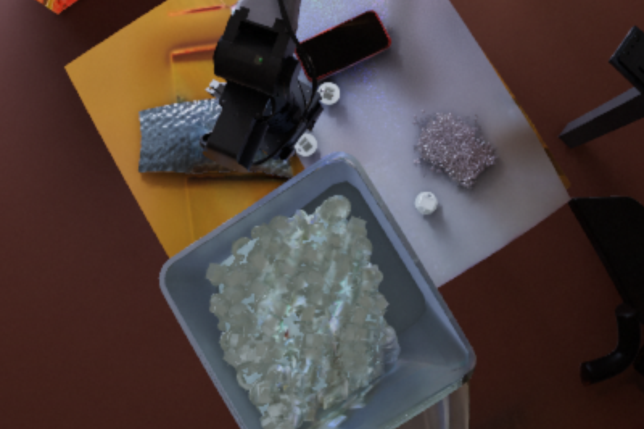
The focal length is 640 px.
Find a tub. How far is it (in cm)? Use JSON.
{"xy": [266, 283], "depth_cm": 80.7}
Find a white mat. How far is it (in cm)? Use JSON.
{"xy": [412, 83], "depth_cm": 91.3}
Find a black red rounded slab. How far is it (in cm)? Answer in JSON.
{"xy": [337, 50], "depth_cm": 92.2}
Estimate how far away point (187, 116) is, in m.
0.933
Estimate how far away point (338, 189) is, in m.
0.896
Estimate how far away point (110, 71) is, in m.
0.988
